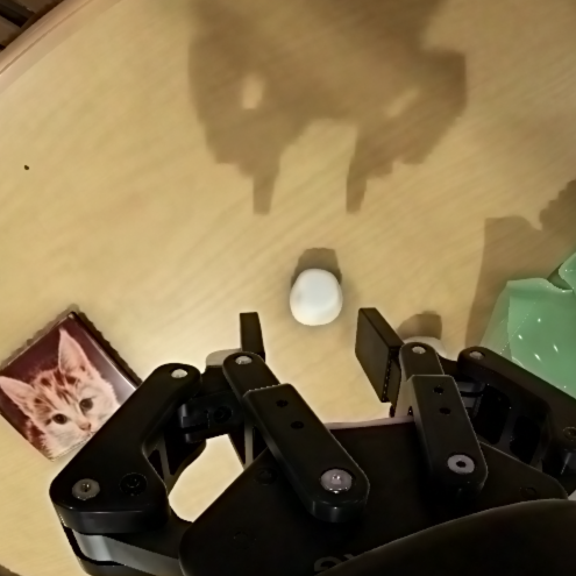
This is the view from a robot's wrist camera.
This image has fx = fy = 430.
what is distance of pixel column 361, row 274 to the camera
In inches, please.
9.6 in from the camera.
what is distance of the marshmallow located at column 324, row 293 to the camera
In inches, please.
8.7 in from the camera.
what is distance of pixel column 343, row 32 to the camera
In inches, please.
7.8 in from the camera.
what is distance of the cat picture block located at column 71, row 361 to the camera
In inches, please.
9.0 in from the camera.
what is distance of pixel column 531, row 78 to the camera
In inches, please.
8.6 in from the camera.
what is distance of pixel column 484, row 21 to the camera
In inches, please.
8.0 in from the camera.
